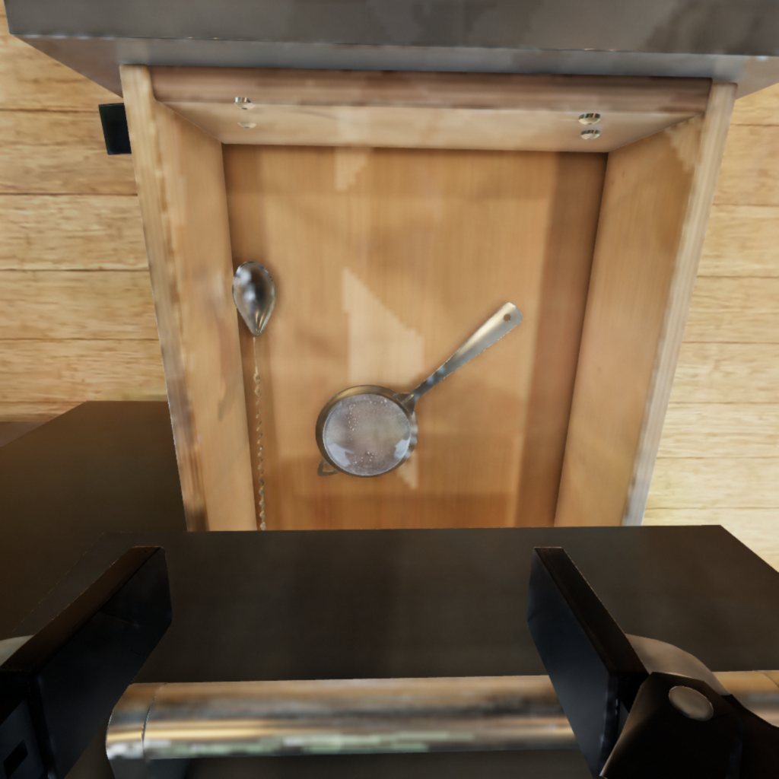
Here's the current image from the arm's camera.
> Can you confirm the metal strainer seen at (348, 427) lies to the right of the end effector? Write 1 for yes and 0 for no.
0
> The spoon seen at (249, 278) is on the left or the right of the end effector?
left
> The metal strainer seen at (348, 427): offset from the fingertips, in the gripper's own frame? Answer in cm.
2.0 centimetres to the left, 2.4 centimetres down and 19.9 centimetres forward
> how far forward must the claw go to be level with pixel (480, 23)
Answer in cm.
7.9 centimetres
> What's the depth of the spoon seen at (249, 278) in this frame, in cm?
28.8 centimetres
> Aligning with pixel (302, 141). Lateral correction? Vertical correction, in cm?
4.3 centimetres to the left and 15.9 centimetres up
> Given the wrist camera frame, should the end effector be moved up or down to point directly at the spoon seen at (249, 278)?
up
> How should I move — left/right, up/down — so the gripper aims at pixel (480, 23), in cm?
4.3 centimetres to the right and 16.6 centimetres up
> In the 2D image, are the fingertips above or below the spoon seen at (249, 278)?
below
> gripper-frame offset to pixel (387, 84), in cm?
0.9 centimetres to the right, 15.7 centimetres up and 10.5 centimetres forward
